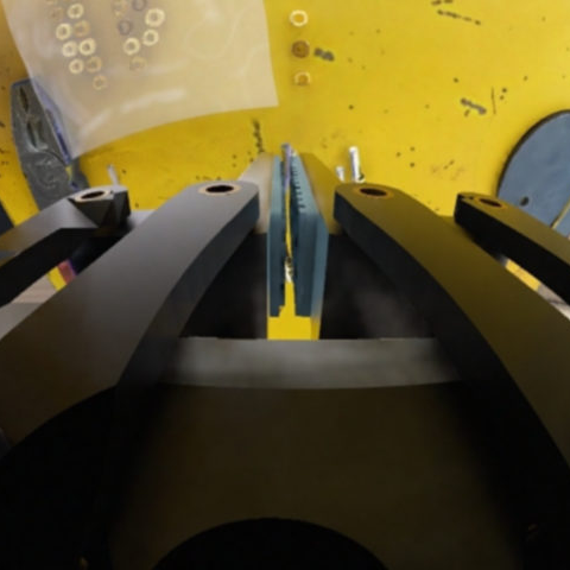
From this vantage point, how far off is the thin rod at 555,223?
(a) 15.2 cm (b) 22.0 cm
a
How far back from the lens is point 64,268?
(a) 11.1 cm (b) 17.0 cm
b
How far from the camera would you say the blue-grey disc at 561,166 is?
(a) 18.7 cm (b) 12.8 cm
b
The red handled pliers at 44,151: less than 6 cm from camera?
(a) Yes (b) No
b
How far is the blue-grey disc at 561,166 away from the thin rod at 555,223?
(a) 7.3 cm (b) 1.9 cm (c) 3.8 cm
c
What distance is there between point 127,457 and the red handled pliers at 44,151?
(a) 15.7 cm (b) 4.4 cm (c) 8.3 cm (d) 2.3 cm
a
Could you tell me how far apart point 130,343 and point 450,398 really are?
2.1 cm.
Depth reading at point 426,378?
(a) 1.1 cm (b) 2.3 cm (c) 4.9 cm
b
